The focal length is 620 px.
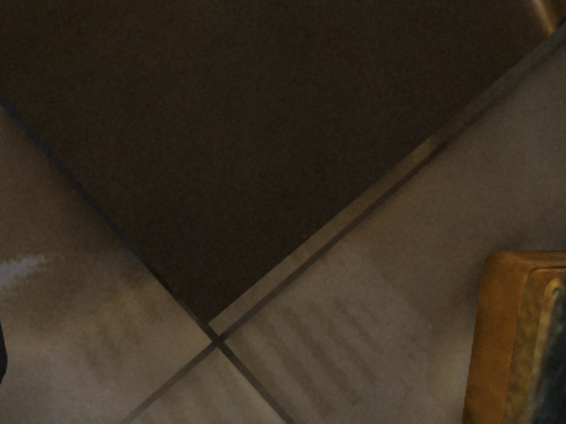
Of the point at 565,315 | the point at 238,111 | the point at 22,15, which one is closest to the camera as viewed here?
the point at 22,15

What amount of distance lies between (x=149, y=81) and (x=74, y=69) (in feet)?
0.055

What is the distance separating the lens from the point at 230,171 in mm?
159

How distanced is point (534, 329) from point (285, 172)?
0.318 feet

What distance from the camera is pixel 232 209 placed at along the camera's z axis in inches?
6.36

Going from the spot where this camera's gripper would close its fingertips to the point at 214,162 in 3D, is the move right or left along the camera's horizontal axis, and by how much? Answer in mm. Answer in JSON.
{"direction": "left", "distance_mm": 20}

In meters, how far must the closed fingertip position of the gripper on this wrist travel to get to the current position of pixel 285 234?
0.069

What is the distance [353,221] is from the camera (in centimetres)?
19.5

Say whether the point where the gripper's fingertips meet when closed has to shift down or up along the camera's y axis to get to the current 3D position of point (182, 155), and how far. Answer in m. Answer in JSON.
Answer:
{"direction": "up", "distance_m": 0.033}

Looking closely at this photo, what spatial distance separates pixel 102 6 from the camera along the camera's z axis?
142mm

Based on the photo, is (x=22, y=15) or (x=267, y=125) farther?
(x=267, y=125)

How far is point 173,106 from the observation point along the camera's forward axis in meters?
0.151

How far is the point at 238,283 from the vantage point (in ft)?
0.545

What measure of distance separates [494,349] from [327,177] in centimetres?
9.2

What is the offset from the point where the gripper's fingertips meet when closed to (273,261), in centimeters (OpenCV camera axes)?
(-0.5, -0.5, 6.8)

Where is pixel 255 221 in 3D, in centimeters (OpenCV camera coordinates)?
(-0.7, 0.3, 16.4)

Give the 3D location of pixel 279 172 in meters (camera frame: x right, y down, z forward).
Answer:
(-0.001, -0.010, 0.164)

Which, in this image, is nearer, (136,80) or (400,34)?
(136,80)

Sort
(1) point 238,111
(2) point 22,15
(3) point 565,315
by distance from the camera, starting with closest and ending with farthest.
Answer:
(2) point 22,15
(1) point 238,111
(3) point 565,315

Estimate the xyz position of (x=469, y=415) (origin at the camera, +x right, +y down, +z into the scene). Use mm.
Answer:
(67, 74, 222)

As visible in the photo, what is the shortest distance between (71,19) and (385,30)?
8.0 cm

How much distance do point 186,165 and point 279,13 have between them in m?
0.045

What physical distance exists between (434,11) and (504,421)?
13.5cm

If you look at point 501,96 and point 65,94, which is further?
point 501,96

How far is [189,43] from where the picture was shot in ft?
0.492

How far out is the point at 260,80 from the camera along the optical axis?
0.158m

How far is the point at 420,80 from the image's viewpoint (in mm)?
174
